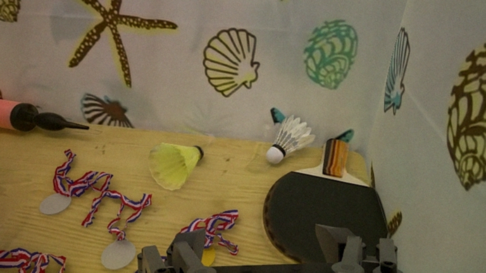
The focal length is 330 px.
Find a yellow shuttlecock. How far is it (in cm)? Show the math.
Location: (167, 170)
Edges: (148, 165), (193, 168)
Size in the image = √((193 − 148)² + (168 − 165)²) = 45 px
Real size ≈ 6.8 cm
Depth = focal length × real size / size in the image = 330 × 6.8 / 45 = 49.9 cm
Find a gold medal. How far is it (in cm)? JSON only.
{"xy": [211, 231], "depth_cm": 41.5}
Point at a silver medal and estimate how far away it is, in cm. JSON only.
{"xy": [123, 256], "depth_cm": 38.3}
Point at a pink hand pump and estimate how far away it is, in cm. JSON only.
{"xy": [19, 114], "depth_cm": 55.5}
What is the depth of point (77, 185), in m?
0.453
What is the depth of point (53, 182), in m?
0.476
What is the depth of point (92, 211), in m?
0.434
